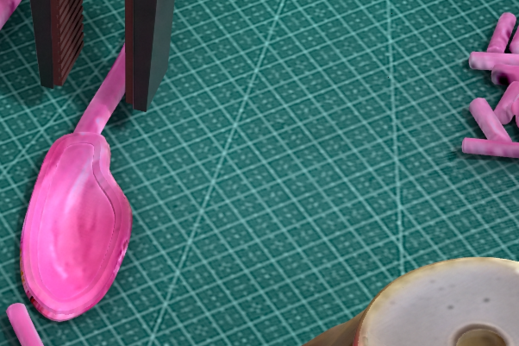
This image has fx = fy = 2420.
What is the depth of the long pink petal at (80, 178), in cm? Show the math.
Physical span ≈ 2.9 cm
Opposite edges: (40, 167), (123, 191)
Apparent span = √((123 - 40)² + (191 - 167)²) = 86 px
Depth = focal length × physical span / apparent span = 2420 × 2.9 / 86 = 81.6 cm
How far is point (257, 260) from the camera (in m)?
0.792
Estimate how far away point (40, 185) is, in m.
0.802
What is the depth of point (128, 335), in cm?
77.0
